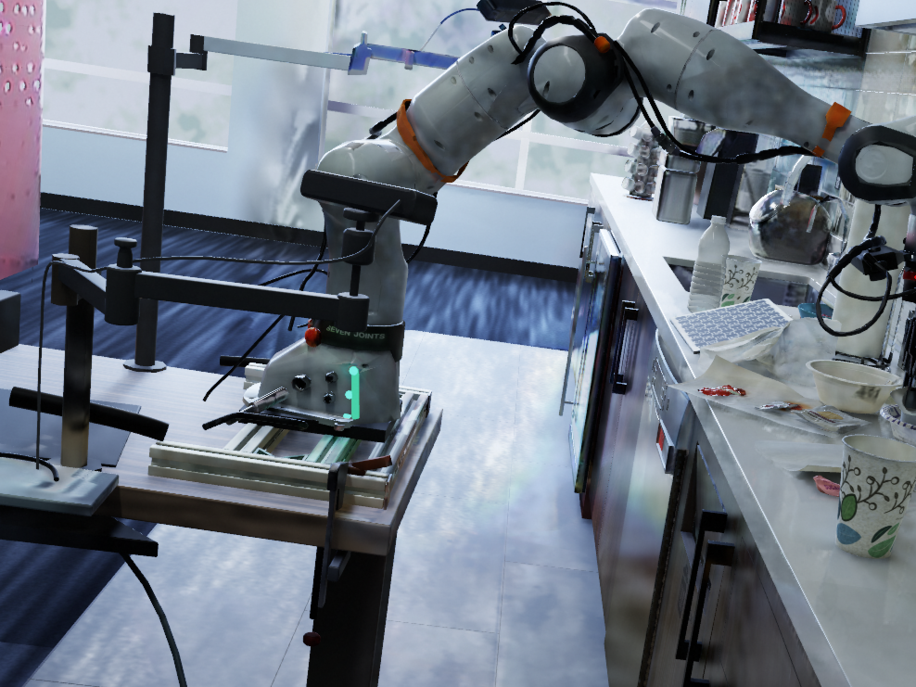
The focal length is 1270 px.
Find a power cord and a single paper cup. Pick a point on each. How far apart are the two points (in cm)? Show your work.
Power cord: pixel (157, 604), depth: about 159.0 cm
Single paper cup: pixel (879, 478), depth: about 129.8 cm
Offset in the image plane: about 85.8 cm
Depth offset = 159.0 - 129.8 = 29.2 cm
Total distance = sqrt(offset in the image plane^2 + depth offset^2) = sqrt(85.8^2 + 29.2^2) = 90.6 cm
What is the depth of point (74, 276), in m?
1.395
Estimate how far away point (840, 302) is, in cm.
221.3
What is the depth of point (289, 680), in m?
2.660
